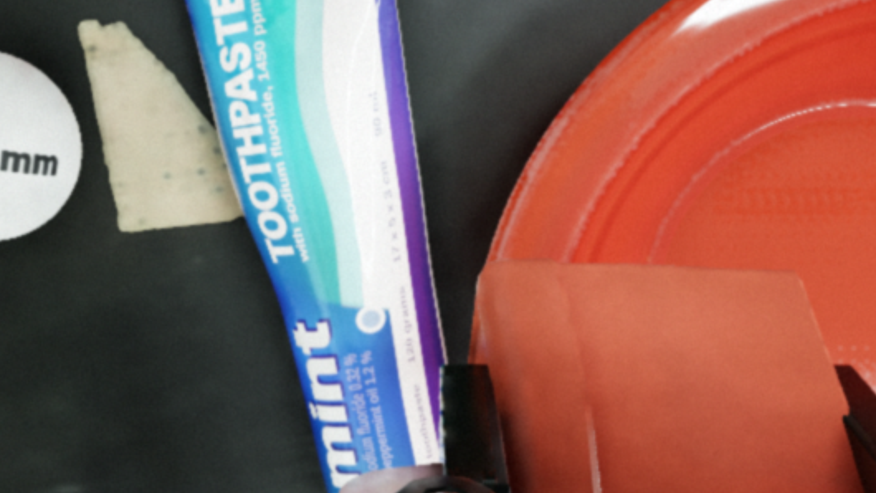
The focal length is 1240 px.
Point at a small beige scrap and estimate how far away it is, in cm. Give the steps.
Location: (172, 182)
Edge pixels: (144, 46), (182, 226)
Apparent size = √((182 - 144)² + (226 - 46)²) = 184 px
Physical size ≈ 4.1 cm
Depth = focal length × physical size / apparent size = 1240 × 4.1 / 184 = 27.6 cm
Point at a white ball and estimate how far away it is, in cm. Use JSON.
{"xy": [23, 144], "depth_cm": 24.8}
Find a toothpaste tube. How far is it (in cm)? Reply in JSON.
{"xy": [341, 240], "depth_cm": 26.2}
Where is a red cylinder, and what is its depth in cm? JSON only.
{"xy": [718, 425], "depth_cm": 15.0}
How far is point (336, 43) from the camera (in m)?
0.255
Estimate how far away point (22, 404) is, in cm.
30.7
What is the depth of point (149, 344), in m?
0.301
